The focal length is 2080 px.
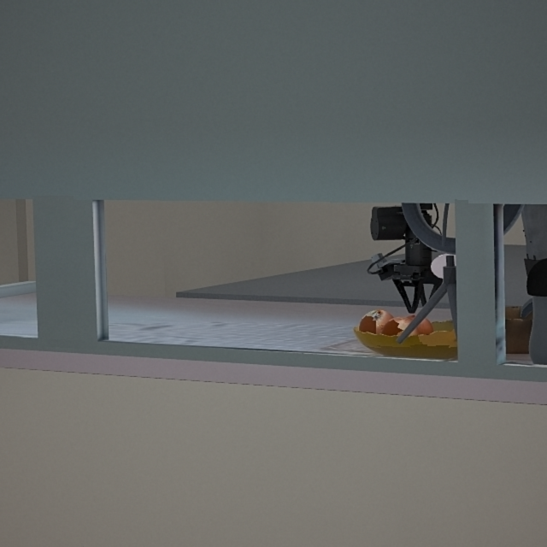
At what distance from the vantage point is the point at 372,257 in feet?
14.594

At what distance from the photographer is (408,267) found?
436.9cm

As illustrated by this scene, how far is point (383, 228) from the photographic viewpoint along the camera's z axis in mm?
4355

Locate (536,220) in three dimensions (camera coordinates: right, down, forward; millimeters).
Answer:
(562, -114, 4448)

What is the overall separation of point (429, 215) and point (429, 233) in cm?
42.5

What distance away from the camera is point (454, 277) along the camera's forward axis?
392.7 cm

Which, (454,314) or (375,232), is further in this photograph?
(375,232)

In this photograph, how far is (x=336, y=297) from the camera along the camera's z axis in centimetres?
641.8

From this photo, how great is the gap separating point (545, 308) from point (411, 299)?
2525 millimetres

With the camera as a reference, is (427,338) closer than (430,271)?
Yes

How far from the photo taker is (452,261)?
155.05 inches

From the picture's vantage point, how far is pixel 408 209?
4.000 meters

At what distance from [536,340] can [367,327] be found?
423 mm

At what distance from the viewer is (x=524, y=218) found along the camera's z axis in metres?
4.465

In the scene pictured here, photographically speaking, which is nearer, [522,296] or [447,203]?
[447,203]

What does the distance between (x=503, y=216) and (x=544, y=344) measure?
0.270 meters

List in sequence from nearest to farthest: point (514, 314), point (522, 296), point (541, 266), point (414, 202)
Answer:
point (541, 266) → point (414, 202) → point (514, 314) → point (522, 296)

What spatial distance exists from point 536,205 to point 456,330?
66.5 cm

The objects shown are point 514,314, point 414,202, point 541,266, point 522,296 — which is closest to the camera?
point 541,266

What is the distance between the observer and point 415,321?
3929 millimetres

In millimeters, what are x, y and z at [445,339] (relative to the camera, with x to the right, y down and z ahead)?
(328, 126, 3966)

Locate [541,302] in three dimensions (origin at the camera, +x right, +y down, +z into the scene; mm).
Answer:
(485, 53, 3764)
